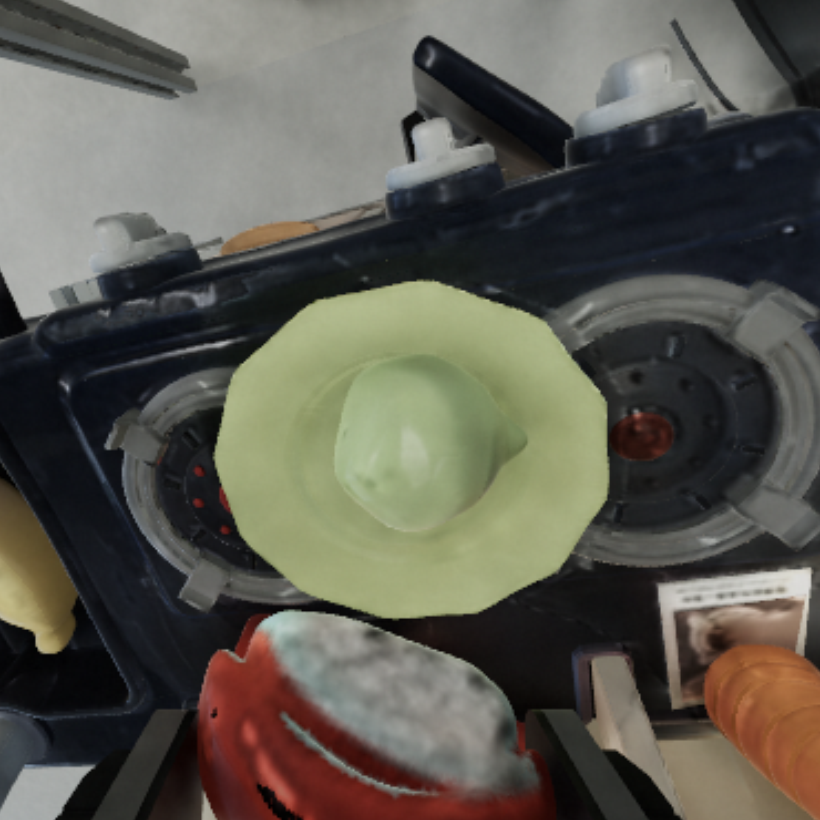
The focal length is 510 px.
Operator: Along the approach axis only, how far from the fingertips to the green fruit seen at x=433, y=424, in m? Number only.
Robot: 0.014
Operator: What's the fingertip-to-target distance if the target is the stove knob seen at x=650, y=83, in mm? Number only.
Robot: 142
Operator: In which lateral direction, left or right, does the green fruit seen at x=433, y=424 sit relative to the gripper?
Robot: right
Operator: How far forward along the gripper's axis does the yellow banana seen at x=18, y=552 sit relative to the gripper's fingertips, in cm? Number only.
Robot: 10.1
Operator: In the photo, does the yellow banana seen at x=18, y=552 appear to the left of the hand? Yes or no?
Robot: Yes.
